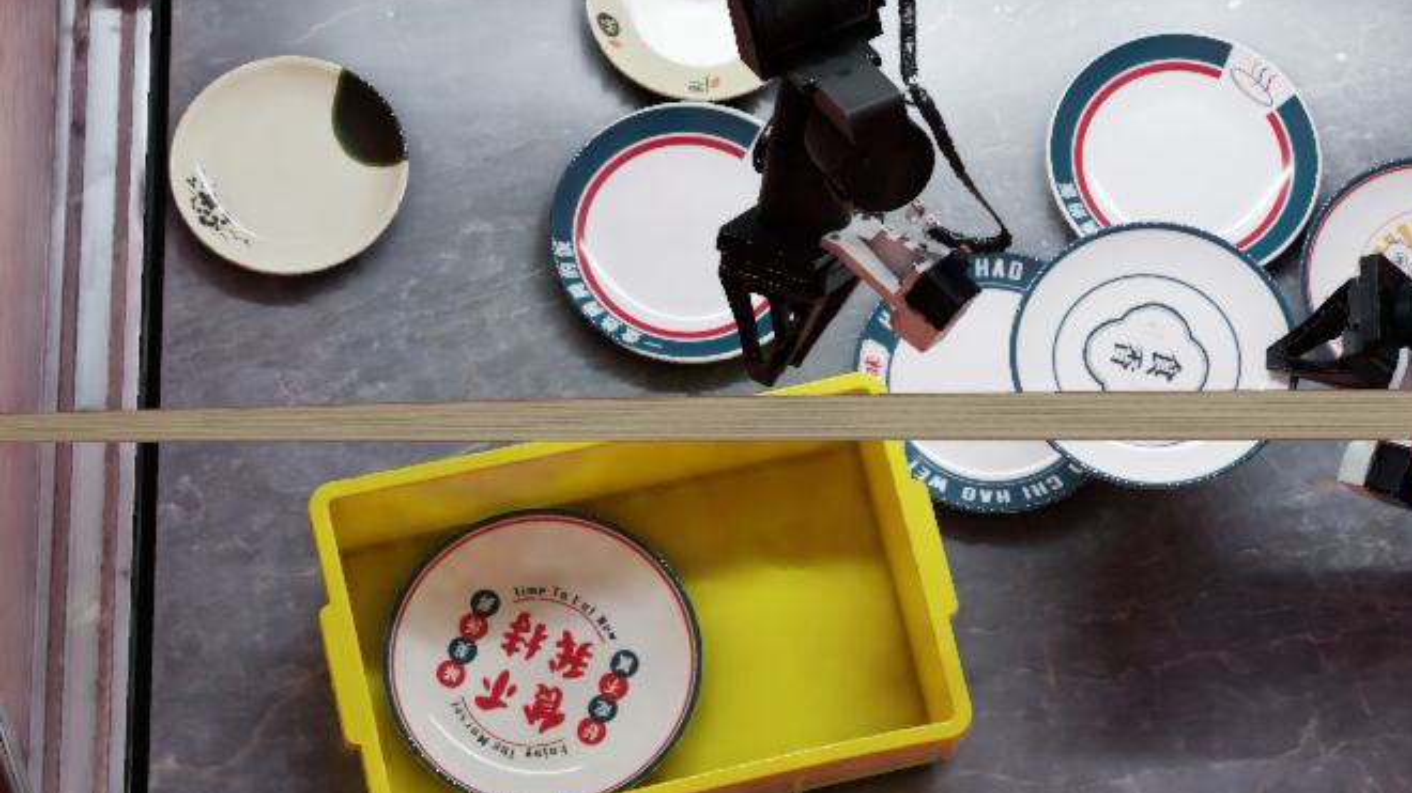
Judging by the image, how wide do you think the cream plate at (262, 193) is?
0.15 metres
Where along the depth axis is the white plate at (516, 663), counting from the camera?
3.14 metres
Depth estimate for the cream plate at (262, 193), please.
3.24 metres
